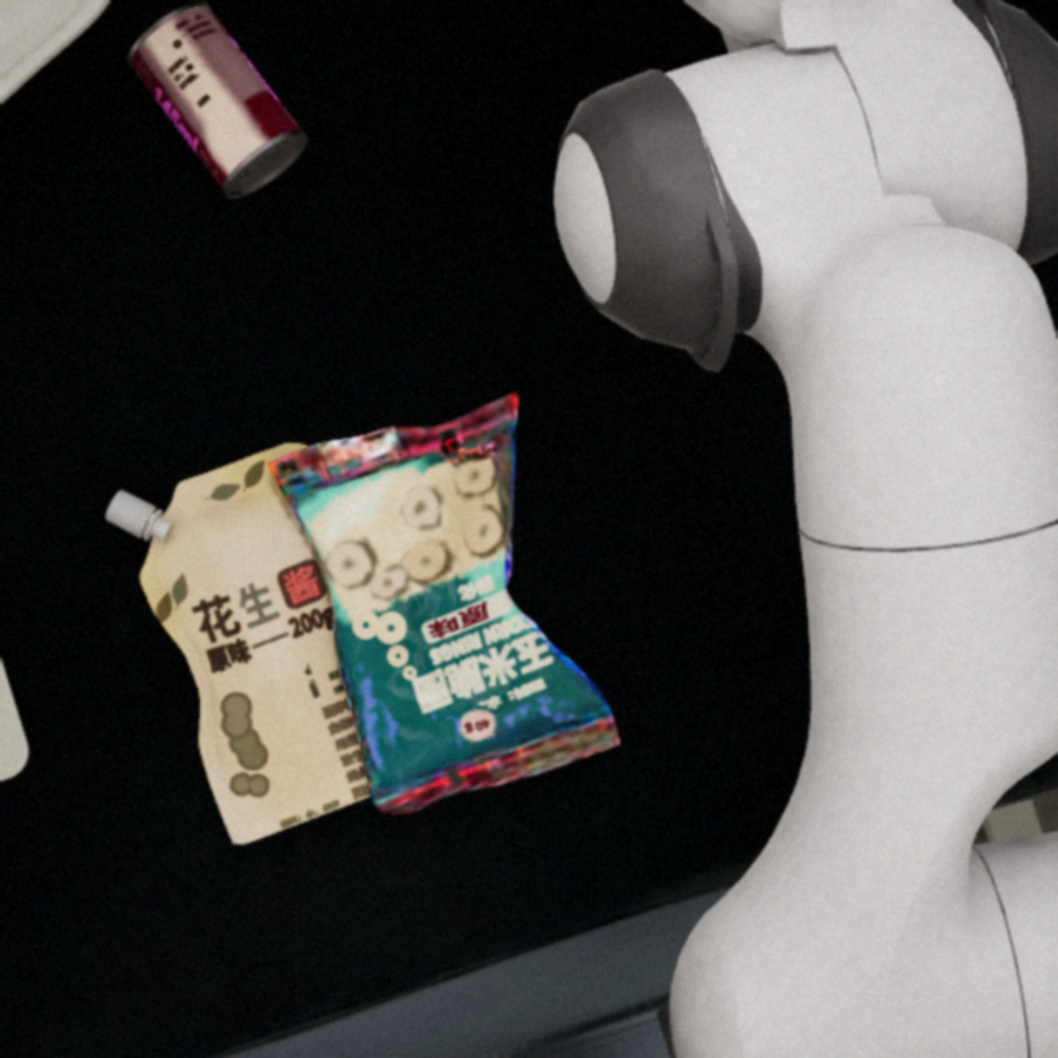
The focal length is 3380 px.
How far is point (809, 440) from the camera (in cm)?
126.4
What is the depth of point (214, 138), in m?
1.712
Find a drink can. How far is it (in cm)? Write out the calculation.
Pixel: (194, 66)
Endpoints: (158, 20), (275, 178)
Span in pixels = sqrt((275 - 158)^2 + (178 - 20)^2) = 197 px
Real span ≈ 10.2 cm
Depth = focal length * real span / span in pixels = 3380 * 10.2 / 197 = 175.0 cm
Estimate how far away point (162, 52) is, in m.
1.718
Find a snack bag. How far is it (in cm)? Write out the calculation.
Pixel: (387, 559)
Endpoints: (393, 426), (500, 783)
Span in pixels = sqrt((500 - 393)^2 + (783 - 426)^2) = 373 px
Real span ≈ 19.0 cm
Depth = focal length * real span / span in pixels = 3380 * 19.0 / 373 = 172.2 cm
